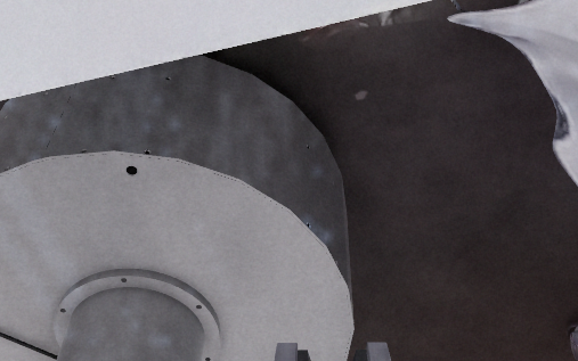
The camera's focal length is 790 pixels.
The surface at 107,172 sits 806 mm from the camera.
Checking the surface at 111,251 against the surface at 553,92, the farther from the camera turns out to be the surface at 111,251.
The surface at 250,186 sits 813 mm from the camera.
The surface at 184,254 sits 871 mm from the camera.
